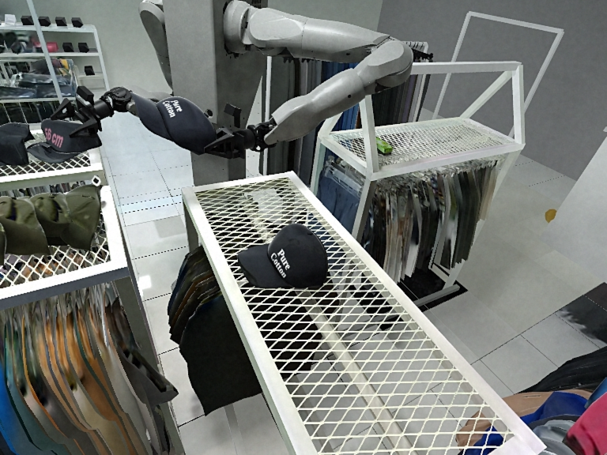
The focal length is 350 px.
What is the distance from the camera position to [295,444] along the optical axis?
548 mm

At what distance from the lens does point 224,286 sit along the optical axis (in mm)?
795

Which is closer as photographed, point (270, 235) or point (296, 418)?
point (296, 418)

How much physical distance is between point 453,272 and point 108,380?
2058 mm

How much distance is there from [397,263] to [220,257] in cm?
101.7

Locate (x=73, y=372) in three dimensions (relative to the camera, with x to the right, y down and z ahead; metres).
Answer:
(-0.586, 0.370, 0.884)

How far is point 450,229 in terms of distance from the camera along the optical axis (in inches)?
67.46

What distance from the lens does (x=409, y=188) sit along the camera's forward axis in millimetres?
1526

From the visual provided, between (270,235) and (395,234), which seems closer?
(270,235)

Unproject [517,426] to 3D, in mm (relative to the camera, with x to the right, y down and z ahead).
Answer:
(378, 351, 612)

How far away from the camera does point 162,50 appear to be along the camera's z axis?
1.324 metres

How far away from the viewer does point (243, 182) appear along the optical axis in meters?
1.165

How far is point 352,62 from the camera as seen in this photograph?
110.0cm

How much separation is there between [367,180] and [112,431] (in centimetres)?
123.8

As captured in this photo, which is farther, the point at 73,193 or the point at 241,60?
the point at 241,60

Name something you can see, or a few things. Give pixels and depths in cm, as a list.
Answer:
- olive cap (85, 200): 85.2 cm
- white rack (273, 385): 62.1 cm
- black cap (184, 118): 89.2 cm

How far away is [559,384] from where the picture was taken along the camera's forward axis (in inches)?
47.32

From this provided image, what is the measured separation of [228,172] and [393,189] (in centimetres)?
70.4
